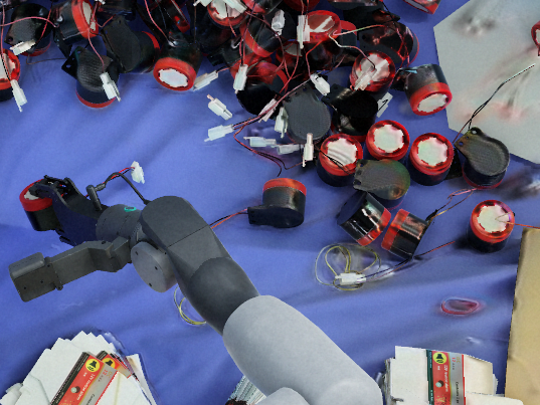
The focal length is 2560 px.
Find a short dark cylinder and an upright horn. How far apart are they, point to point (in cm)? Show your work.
Short dark cylinder: pixel (383, 179), depth ≈ 309.0 cm
Upright horn: pixel (492, 231), depth ≈ 307.6 cm
Gap across the image ≈ 14.4 cm
Depth gap = 309.0 - 307.6 = 1.4 cm
Straight-line distance = √(gap across the image² + depth gap²) = √(14.4² + 1.4²) = 14.5 cm
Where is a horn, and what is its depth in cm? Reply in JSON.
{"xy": [399, 239], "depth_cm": 305.8}
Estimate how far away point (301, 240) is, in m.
3.100
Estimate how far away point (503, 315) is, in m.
3.075
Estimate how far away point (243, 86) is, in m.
3.122
